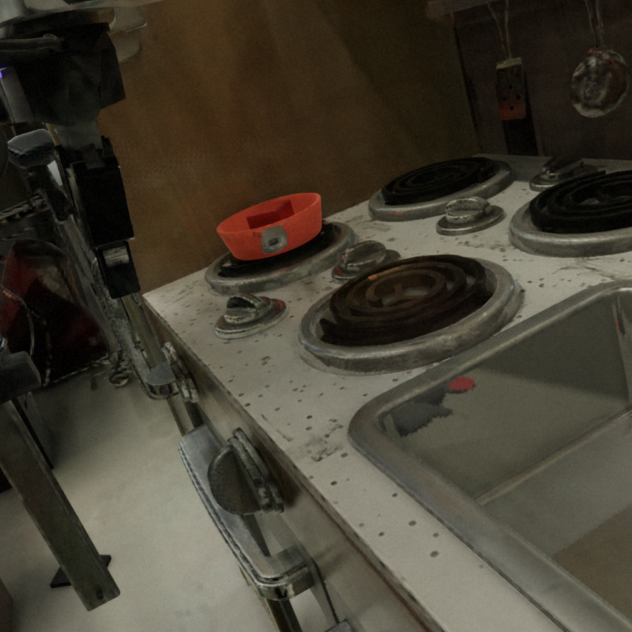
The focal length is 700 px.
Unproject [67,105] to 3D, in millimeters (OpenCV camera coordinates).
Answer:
(-153, -129, 433)

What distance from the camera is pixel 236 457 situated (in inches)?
16.09

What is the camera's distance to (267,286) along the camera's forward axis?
0.542 metres

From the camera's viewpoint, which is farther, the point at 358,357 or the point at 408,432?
the point at 358,357

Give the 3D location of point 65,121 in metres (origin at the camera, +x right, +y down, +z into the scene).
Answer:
(-0.155, -0.120, 0.434)

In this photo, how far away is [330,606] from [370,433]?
0.562 ft

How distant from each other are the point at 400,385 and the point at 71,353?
74.90 inches

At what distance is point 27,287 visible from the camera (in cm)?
203.7

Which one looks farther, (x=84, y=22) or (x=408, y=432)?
(x=84, y=22)

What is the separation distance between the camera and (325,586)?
0.419 metres

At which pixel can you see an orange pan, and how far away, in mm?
[240, 239], 553 mm

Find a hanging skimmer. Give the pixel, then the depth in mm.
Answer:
(589, 92), 506 mm

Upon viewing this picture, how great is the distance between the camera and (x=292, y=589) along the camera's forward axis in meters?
0.444

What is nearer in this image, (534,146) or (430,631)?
(430,631)

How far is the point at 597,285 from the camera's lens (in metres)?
0.382

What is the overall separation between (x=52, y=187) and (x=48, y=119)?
4.439ft

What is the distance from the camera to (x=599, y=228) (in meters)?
0.430

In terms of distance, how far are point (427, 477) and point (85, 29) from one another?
0.336 m

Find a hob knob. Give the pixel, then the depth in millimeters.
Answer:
[361,253], 513 millimeters

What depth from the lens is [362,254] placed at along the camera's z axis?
1.684ft
